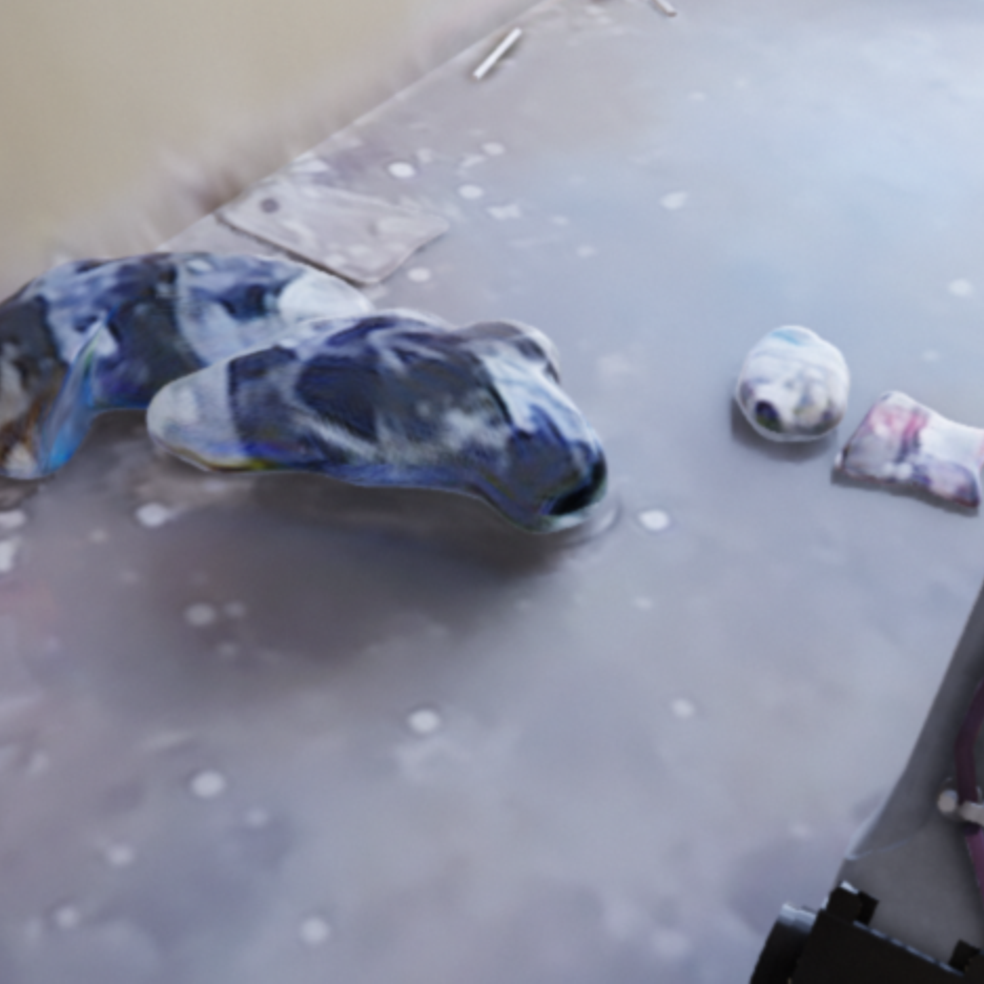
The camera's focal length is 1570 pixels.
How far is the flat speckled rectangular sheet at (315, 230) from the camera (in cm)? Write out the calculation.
True span ≈ 14.6 cm
Endpoints: (216, 210), (413, 251)
Apparent span = √((413 − 216)² + (251 − 210)²) = 201 px
Depth = focal length × true span ÷ apparent span = 1570 × 14.6 ÷ 201 = 114.0 cm
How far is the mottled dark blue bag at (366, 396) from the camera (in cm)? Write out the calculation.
True span ≈ 22.4 cm
Endpoints: (208, 367), (598, 440)
Apparent span = √((598 − 208)² + (440 − 367)²) = 397 px
Depth = focal length × true span ÷ apparent span = 1570 × 22.4 ÷ 397 = 88.6 cm
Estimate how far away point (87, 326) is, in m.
0.905
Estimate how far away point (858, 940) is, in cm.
53.7
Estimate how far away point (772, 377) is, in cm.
101.5
